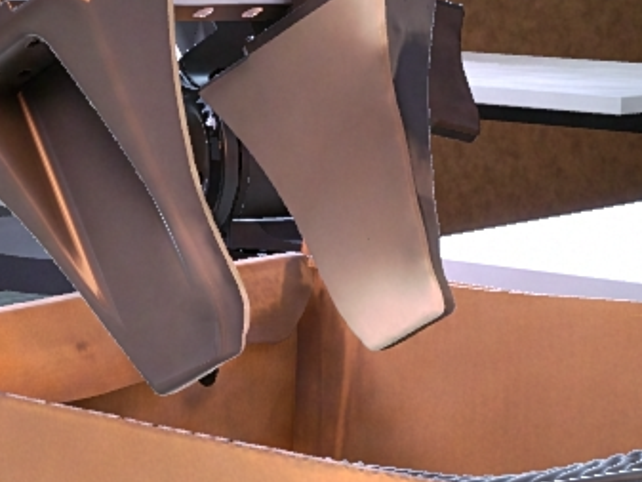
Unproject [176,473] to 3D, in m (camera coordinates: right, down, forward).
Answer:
(-0.031, 0.050, 0.498)

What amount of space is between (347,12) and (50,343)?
0.21 meters

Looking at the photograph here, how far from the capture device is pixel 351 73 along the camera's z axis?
0.47 m

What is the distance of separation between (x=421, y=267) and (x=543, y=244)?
4.123ft

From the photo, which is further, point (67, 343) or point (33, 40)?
point (67, 343)

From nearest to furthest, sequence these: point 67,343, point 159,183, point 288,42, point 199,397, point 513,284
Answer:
point 159,183 → point 288,42 → point 67,343 → point 199,397 → point 513,284

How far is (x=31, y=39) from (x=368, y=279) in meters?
0.10

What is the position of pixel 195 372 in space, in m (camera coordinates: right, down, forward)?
(-0.022, 0.023, 0.408)

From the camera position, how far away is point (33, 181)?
420 mm

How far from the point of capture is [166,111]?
1.333 ft

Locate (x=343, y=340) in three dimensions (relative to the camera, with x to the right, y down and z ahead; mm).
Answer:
(7, 31, 733)

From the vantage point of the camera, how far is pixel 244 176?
0.95m

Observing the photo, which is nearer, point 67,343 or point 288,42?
point 288,42

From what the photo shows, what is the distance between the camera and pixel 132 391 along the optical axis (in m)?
0.68

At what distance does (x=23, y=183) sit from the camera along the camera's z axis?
0.42m

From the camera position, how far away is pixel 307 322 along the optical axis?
742 mm

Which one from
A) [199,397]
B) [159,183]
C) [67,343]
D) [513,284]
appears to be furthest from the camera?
[513,284]

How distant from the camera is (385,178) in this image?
1.516ft

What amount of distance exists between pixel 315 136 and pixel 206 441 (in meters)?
0.07

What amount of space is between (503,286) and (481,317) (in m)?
0.91

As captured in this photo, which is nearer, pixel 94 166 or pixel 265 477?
pixel 94 166

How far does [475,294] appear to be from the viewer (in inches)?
27.49

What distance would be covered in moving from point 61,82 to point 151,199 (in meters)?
0.03
